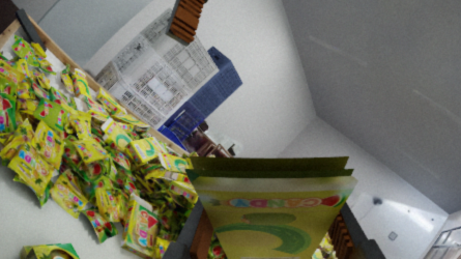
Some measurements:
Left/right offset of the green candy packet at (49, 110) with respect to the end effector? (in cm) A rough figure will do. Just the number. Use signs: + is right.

-37

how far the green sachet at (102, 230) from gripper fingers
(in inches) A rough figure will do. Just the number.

13

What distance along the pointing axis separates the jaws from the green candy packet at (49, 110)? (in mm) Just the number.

187

